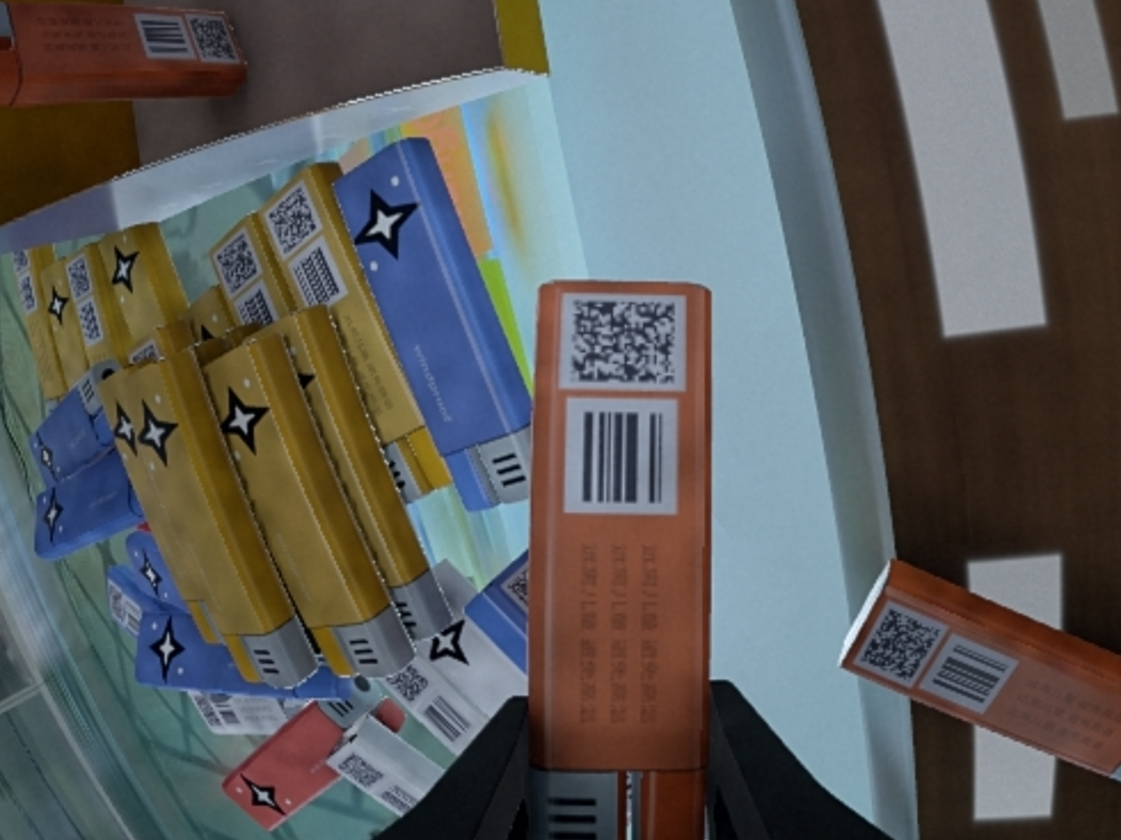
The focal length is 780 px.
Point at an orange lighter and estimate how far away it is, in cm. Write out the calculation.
Pixel: (644, 365)
Endpoints: (528, 573), (710, 573)
Apparent size = 710 - 528 = 182 px
Real size ≈ 2.4 cm
Depth = focal length · real size / apparent size = 780 · 2.4 / 182 = 10.3 cm
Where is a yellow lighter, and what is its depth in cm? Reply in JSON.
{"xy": [330, 587], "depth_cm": 16.2}
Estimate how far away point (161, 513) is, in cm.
18.1
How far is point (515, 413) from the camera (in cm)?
16.1
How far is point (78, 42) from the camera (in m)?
0.124
